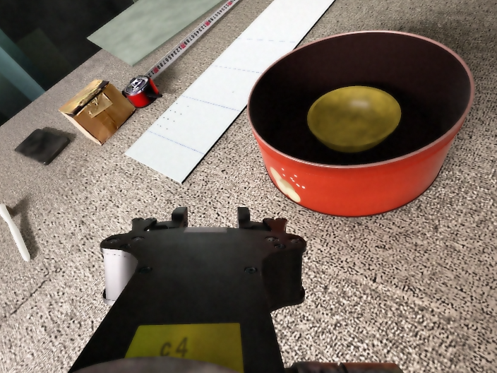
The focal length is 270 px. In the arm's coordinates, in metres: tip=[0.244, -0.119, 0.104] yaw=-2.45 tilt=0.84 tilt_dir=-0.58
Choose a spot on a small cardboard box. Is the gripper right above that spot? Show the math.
Small cardboard box: pixel (101, 111)
Where the gripper would land: (257, 278)
Error right in the picture ~ -0.270 m
Error up in the picture ~ 0.321 m
Picture right, in the arm's axes = (cos(yaw), sin(yaw)) = (cos(-2.45), sin(-2.45)) = (-0.770, -0.638)
Picture up, in the arm's axes = (-sin(yaw), cos(yaw)) = (0.638, -0.770)
Move = error right * picture right + error up * picture up = -0.270 * (-0.770, -0.638) + 0.321 * (0.638, -0.770) = (0.413, -0.075) m
New position = tip + move = (0.244, -0.119) + (0.413, -0.075) = (0.657, -0.194) m
Distance to move = sqrt(0.413**2 + (-0.075)**2) = 0.420 m
Lined up (within 0.02 m)? 0.420 >= 0.02, so no
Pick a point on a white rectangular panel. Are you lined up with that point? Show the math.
White rectangular panel: pixel (202, 122)
Where the gripper would land: (257, 278)
Error right in the picture ~ -0.075 m
Error up in the picture ~ 0.266 m
Picture right, in the arm's axes = (cos(yaw), sin(yaw)) = (cos(-2.45), sin(-2.45)) = (-0.770, -0.638)
Picture up, in the arm's axes = (-sin(yaw), cos(yaw)) = (0.638, -0.770)
Move = error right * picture right + error up * picture up = -0.075 * (-0.770, -0.638) + 0.266 * (0.638, -0.770) = (0.227, -0.157) m
New position = tip + move = (0.244, -0.119) + (0.227, -0.157) = (0.471, -0.276) m
Distance to move = sqrt(0.227**2 + (-0.157)**2) = 0.276 m
Lined up (within 0.02 m)? 0.276 >= 0.02, so no
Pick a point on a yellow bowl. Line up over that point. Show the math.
Yellow bowl: pixel (359, 116)
Where the gripper would land: (257, 278)
Error right in the picture ~ 0.158 m
Error up in the picture ~ 0.192 m
Picture right, in the arm's axes = (cos(yaw), sin(yaw)) = (cos(-2.45), sin(-2.45)) = (-0.770, -0.638)
Picture up, in the arm's axes = (-sin(yaw), cos(yaw)) = (0.638, -0.770)
Move = error right * picture right + error up * picture up = 0.158 * (-0.770, -0.638) + 0.192 * (0.638, -0.770) = (0.001, -0.249) m
New position = tip + move = (0.244, -0.119) + (0.001, -0.249) = (0.245, -0.368) m
Distance to move = sqrt(0.001**2 + (-0.249)**2) = 0.249 m
Lined up before the move (within 0.02 m)? 0.249 >= 0.02, so no
